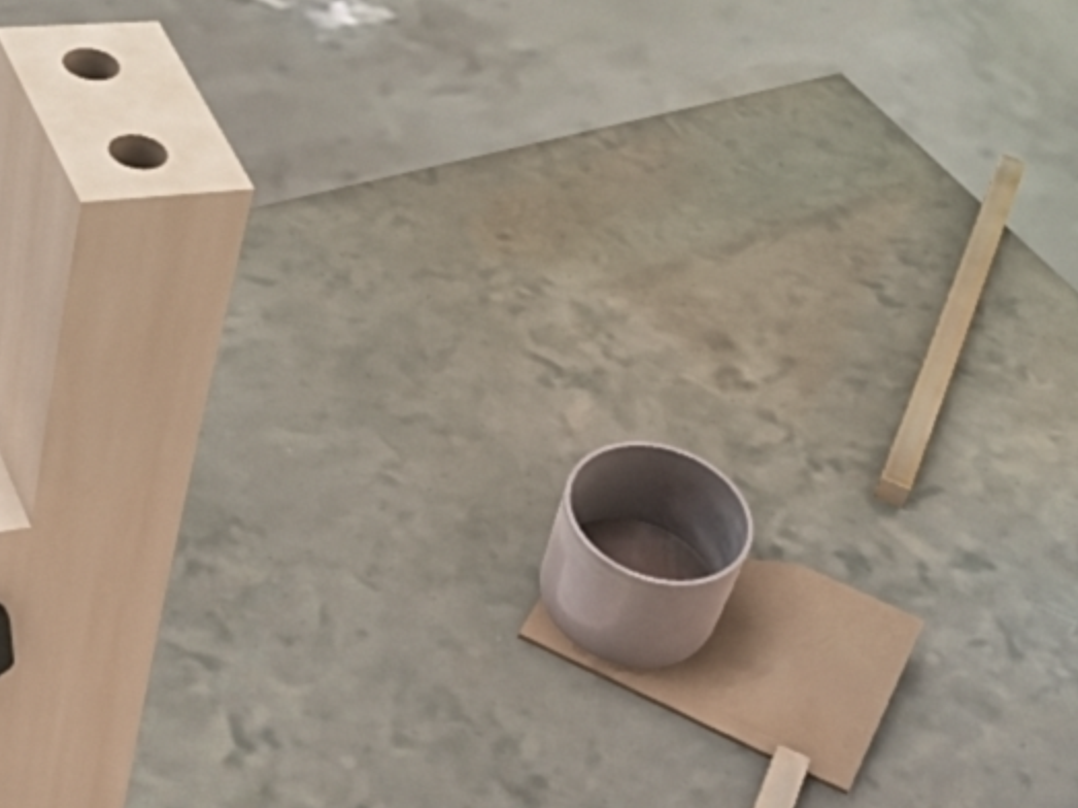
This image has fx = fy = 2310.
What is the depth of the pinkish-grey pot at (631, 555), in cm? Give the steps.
True span ≈ 9.6 cm
Edge pixels: (609, 661), (680, 449)
Span in pixels = √((680 - 609)² + (661 - 449)²) = 224 px
Distance = focal length · true span / span in pixels = 2310 · 9.6 / 224 = 99.0 cm
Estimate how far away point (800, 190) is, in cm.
122.2
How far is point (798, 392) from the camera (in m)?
1.113
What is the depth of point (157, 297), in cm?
37.3
